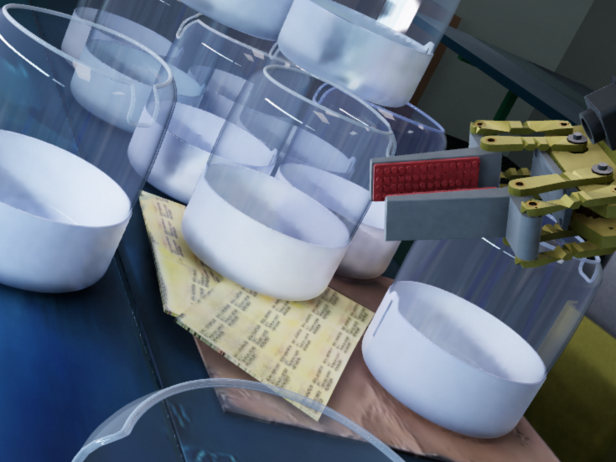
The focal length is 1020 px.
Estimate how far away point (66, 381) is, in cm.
75.6
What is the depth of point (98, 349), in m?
0.818
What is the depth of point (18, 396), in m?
0.713
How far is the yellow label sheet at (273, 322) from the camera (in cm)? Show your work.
Actual span ≈ 14.9 cm
Endpoints: (211, 289), (347, 361)
Span in pixels = √((347 - 211)² + (361 - 289)²) = 154 px
Distance from the camera = focal length · actual span / span in pixels = 1020 · 14.9 / 154 = 98.7 cm
